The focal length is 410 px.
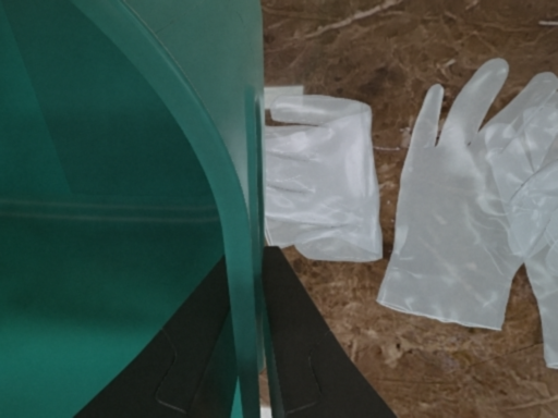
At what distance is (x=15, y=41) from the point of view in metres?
0.186

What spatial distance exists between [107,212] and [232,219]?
205mm

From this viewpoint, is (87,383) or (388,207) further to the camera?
(388,207)

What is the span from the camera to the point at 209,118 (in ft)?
0.155

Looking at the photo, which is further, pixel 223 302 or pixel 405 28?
pixel 405 28

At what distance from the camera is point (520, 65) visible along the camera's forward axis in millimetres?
347

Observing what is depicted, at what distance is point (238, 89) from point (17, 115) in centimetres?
18.5

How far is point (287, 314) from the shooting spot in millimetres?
77

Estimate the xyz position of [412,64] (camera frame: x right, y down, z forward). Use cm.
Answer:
(11.9, -12.8, 36.7)

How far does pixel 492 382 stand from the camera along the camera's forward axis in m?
0.335

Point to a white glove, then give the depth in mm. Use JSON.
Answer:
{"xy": [478, 231], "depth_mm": 337}

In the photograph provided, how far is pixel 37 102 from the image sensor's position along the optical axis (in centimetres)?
20.3

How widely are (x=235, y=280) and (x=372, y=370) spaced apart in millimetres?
333

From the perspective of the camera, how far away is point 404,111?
36.6 centimetres

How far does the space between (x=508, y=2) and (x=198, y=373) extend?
410 mm

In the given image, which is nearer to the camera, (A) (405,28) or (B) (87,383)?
(B) (87,383)

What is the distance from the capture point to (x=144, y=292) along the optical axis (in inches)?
7.79

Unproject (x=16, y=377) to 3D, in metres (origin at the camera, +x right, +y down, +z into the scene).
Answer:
(-0.105, 0.067, 0.165)
